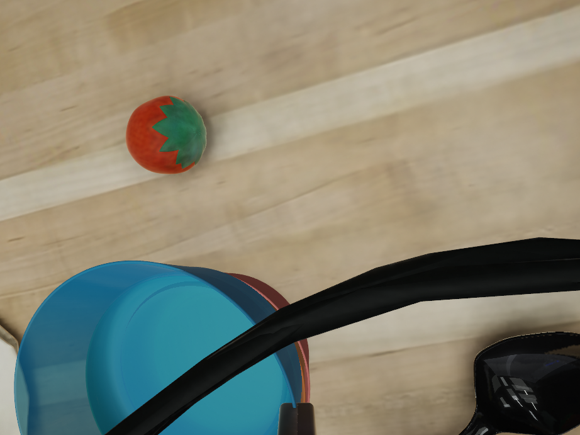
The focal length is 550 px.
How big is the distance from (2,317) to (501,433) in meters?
0.335

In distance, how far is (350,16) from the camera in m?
0.305

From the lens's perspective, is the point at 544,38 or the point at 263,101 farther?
the point at 263,101

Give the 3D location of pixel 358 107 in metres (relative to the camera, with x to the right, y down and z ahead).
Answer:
(0.038, -0.061, 0.309)

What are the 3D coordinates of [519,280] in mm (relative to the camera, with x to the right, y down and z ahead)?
(32, 9, 76)

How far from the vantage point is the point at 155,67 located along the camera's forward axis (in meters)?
0.339

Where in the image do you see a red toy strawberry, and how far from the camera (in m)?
(167, 128), 0.295 m

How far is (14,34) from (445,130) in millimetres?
281

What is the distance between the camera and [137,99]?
0.345 m

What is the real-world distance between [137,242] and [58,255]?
0.198 feet

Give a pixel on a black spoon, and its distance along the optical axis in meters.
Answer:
(540, 366), 0.288 meters

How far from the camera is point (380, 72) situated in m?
0.304

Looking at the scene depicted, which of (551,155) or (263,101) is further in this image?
(263,101)

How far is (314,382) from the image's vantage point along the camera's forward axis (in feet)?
1.091

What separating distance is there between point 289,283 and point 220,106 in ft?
0.373

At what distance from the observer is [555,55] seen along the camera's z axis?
0.280m

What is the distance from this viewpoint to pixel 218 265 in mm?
341

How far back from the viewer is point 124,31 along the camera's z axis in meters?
0.342

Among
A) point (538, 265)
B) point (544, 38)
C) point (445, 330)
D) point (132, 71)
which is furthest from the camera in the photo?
point (132, 71)
